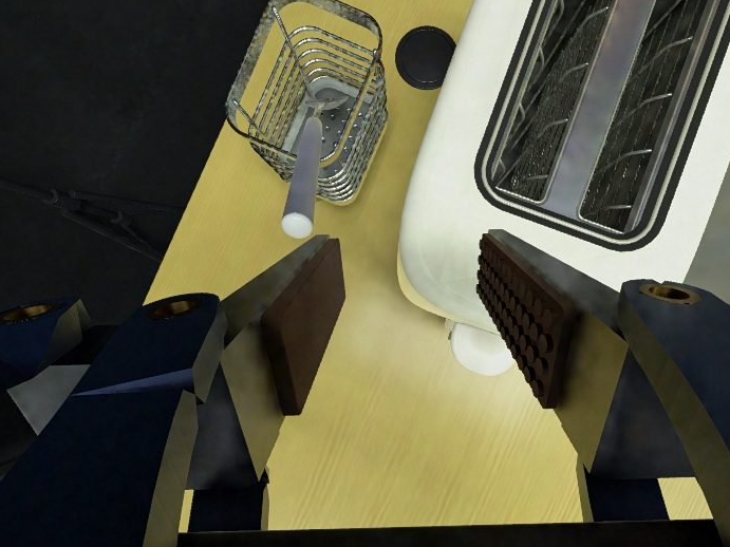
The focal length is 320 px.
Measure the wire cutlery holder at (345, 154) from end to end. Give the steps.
Real span ~ 11.1 cm
Opposite edges: (242, 61), (386, 123)
Span in the image = sqrt((386 - 242)**2 + (123 - 61)**2) = 157 px
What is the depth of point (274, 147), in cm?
19.7
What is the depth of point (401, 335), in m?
0.301
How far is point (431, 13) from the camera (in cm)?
30.1
